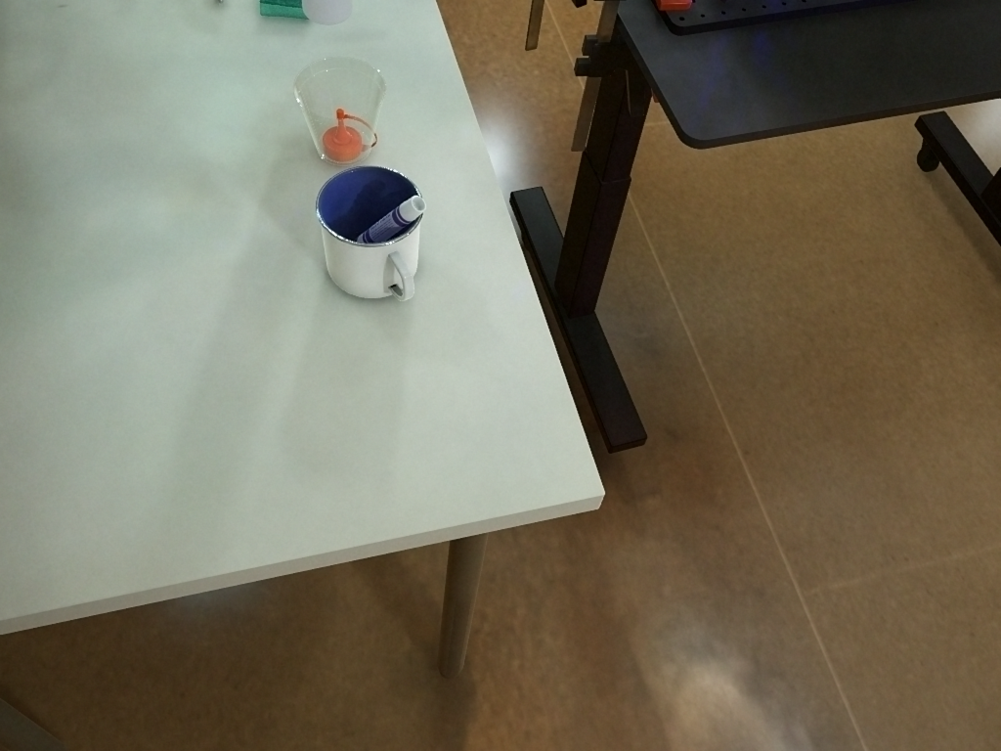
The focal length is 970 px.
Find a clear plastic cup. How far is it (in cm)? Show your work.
Location: (349, 91)
Edges: (327, 57), (368, 156)
Size in pixels = sqrt((368 - 327)^2 + (156 - 57)^2) = 107 px
Real size ≈ 10.6 cm
Distance = focal length * real size / size in pixels = 970 * 10.6 / 107 = 96.1 cm
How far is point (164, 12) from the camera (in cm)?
112.4
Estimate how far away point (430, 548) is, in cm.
156.2
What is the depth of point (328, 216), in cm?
91.6
